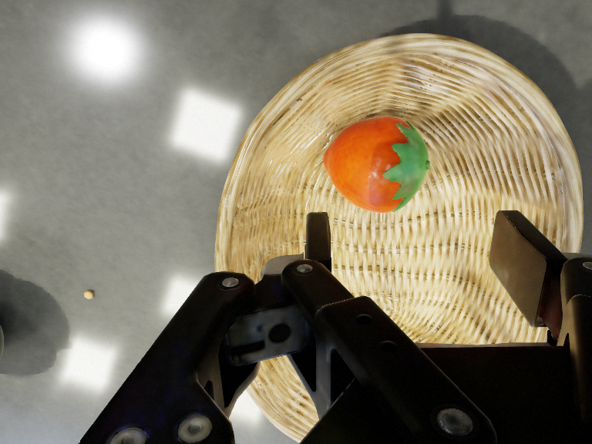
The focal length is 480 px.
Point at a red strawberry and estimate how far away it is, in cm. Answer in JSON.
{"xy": [386, 146], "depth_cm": 20.4}
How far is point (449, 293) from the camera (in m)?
0.279
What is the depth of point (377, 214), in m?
0.257
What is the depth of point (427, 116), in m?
0.232
